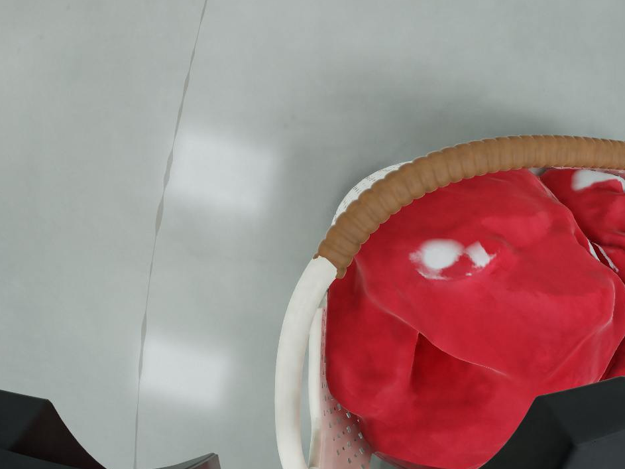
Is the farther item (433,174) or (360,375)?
(360,375)

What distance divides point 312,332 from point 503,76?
9.55 inches

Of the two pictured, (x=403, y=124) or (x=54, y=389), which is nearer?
(x=403, y=124)

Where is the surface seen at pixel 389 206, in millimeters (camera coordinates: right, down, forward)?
(28, -10, 148)

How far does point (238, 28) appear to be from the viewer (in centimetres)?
26.6

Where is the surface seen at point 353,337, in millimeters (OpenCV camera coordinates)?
(25, 62, 244)

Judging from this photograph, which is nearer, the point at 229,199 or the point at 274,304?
the point at 229,199

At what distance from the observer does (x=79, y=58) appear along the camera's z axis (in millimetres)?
260

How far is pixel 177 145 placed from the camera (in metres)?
0.28

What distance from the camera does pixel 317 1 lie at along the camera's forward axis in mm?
264

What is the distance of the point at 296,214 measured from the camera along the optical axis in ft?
0.99

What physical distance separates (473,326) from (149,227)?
23.6 centimetres

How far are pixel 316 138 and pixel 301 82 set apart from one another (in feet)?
0.14

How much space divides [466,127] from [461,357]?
18.2cm

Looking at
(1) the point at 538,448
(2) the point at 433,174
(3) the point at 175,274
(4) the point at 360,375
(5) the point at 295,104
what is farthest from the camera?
(3) the point at 175,274

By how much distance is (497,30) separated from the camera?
27.7 centimetres

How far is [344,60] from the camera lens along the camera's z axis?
27.7 centimetres

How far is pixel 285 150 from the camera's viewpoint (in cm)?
29.0

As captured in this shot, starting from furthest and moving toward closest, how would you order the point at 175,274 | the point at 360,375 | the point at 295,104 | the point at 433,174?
1. the point at 175,274
2. the point at 295,104
3. the point at 360,375
4. the point at 433,174

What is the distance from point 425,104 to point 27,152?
31.5 cm

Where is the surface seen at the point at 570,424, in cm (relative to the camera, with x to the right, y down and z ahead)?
(3.3, 2.4, 4.2)

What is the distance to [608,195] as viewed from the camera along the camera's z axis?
223 mm

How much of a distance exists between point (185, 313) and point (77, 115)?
0.584ft
